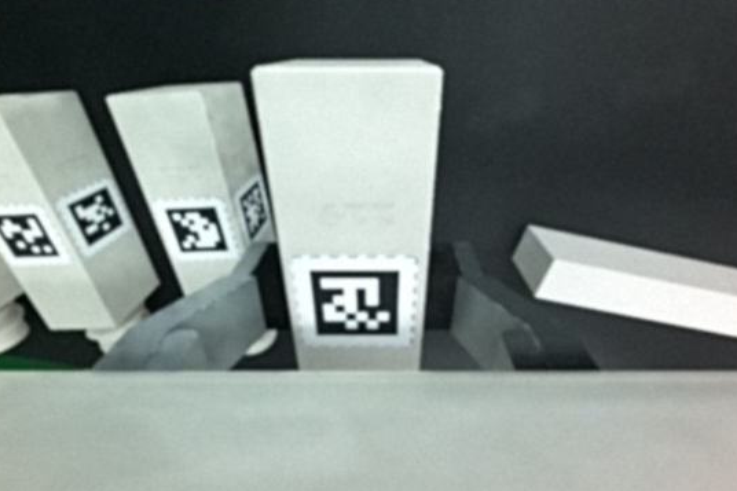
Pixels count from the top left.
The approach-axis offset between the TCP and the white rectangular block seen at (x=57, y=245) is 29 mm.
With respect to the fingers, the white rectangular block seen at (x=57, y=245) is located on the left.
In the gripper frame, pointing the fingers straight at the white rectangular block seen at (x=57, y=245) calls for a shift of 123 mm to the left and 14 mm down.
